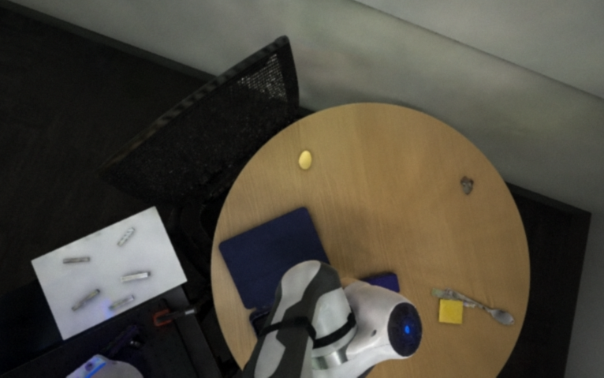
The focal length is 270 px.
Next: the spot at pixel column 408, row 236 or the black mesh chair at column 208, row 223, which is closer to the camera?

the spot at pixel column 408, row 236

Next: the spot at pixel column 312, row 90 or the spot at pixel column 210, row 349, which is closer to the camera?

the spot at pixel column 210, row 349

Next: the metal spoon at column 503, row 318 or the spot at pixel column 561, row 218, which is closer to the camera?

the metal spoon at column 503, row 318

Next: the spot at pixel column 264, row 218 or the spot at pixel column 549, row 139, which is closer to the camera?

the spot at pixel column 264, row 218

